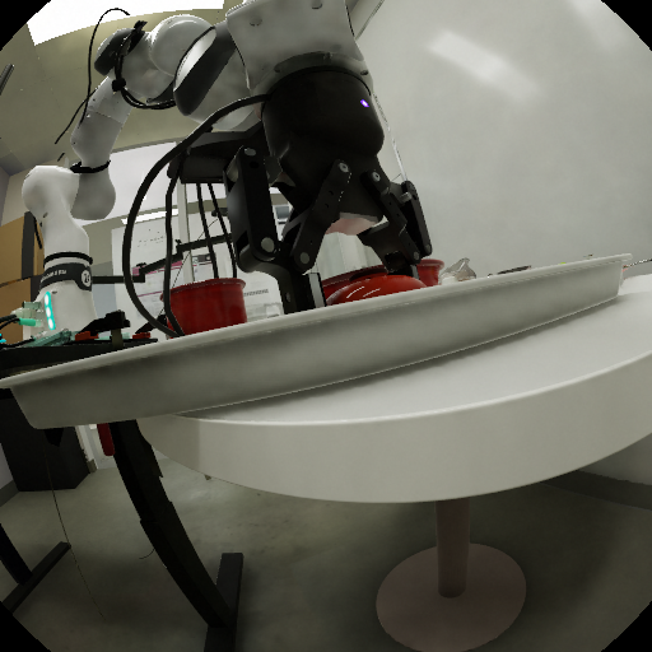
the white tray at 136,394 distance from viewpoint (inches): 4.0
which nearer the spot at 456,520 or the spot at 240,238: spot at 240,238
less depth (the spot at 306,637 vs the spot at 447,117): spot at 306,637
camera range gap the spot at 450,201 over the spot at 200,38 (inches): 34.0
the spot at 80,378 range from camera (inches): 3.7
dist the spot at 456,520 to the white tray at 136,394 (inches): 23.6
